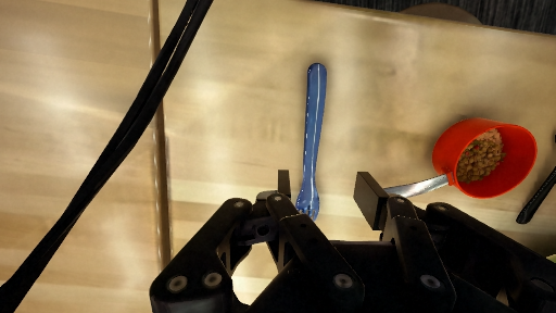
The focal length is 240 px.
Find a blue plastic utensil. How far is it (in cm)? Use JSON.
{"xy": [315, 82], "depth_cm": 22.1}
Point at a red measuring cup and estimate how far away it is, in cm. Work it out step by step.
Position in the image: (444, 152)
Opposite edges: (460, 190), (461, 120)
Span in pixels = √((461 − 460)² + (190 − 120)²) = 70 px
Real span ≈ 6.8 cm
Distance = focal length × real span ÷ span in pixels = 240 × 6.8 ÷ 70 = 23.3 cm
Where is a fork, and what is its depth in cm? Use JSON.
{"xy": [534, 200], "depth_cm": 27.1}
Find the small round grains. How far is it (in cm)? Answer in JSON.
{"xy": [497, 140], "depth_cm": 24.2}
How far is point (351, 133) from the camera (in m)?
0.247
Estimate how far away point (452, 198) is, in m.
0.276
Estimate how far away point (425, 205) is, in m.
0.279
